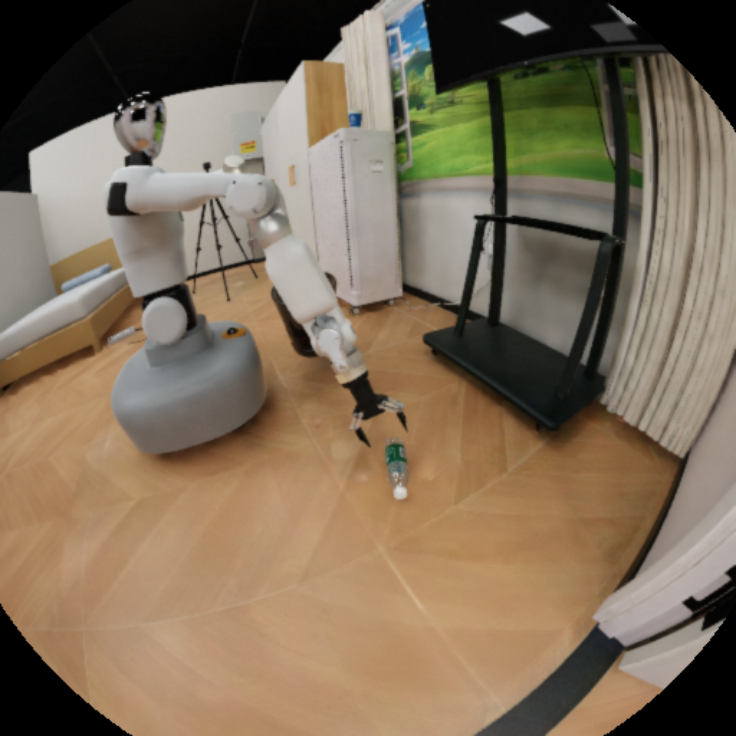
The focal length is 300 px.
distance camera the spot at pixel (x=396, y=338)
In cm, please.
roughly 143.6 cm
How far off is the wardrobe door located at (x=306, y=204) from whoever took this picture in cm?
roughly 191.0 cm
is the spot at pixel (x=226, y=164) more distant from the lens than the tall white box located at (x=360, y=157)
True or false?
false
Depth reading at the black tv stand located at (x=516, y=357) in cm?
roughly 104.5 cm
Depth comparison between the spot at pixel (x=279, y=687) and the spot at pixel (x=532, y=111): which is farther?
the spot at pixel (x=532, y=111)
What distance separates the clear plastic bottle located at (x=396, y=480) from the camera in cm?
roughly 68.1 cm
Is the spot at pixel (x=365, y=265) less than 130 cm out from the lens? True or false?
false
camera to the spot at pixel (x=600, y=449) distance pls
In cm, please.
roughly 71.6 cm
